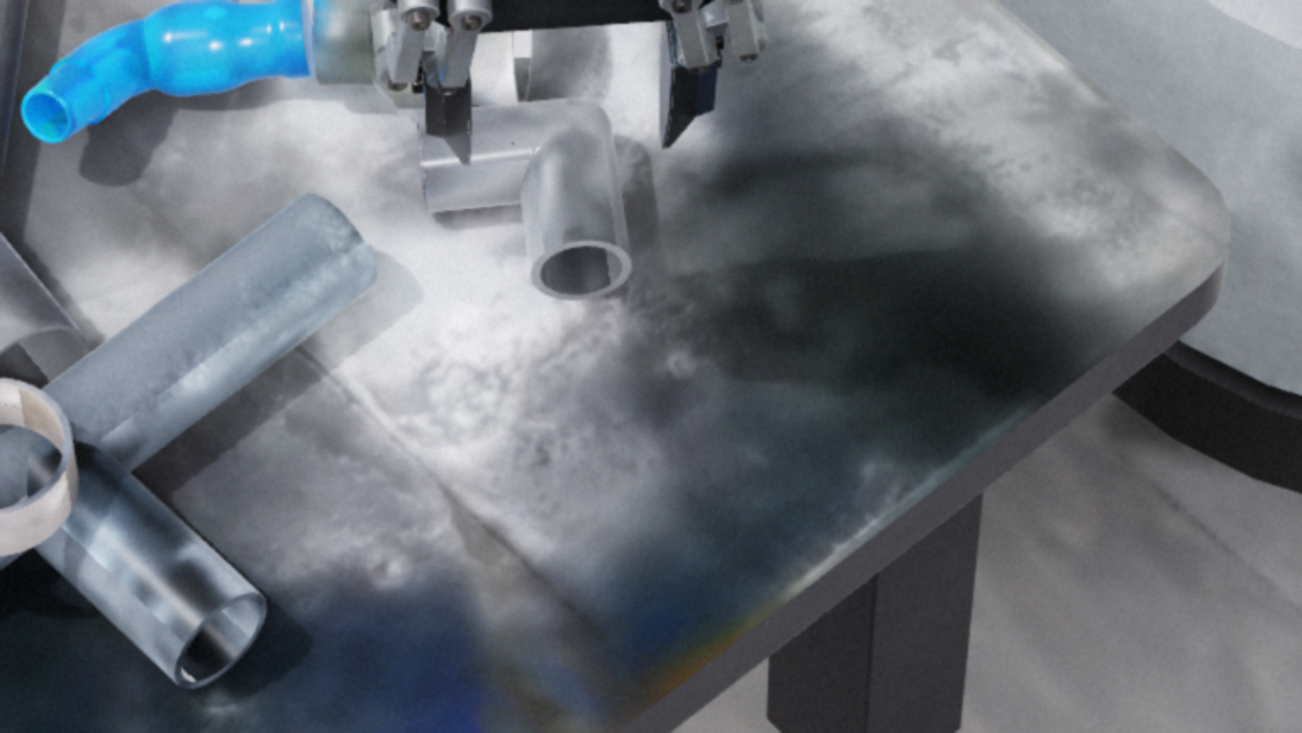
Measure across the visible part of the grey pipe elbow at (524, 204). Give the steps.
Physical size ≈ 5.3 cm
Edge pixels: (514, 103), (532, 283)
Size in pixels = √((532 − 514)² + (283 − 103)²) = 181 px
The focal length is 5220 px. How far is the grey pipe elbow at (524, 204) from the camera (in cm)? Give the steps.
Distance from the camera = focal length × physical size ÷ size in pixels = 5220 × 5.3 ÷ 181 = 152.9 cm
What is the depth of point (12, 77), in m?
1.470
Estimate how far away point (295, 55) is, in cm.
146.6
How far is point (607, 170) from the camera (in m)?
1.441
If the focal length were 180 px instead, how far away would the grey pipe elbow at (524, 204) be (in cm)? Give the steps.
Distance from the camera = focal length × physical size ÷ size in pixels = 180 × 5.3 ÷ 181 = 5.3 cm
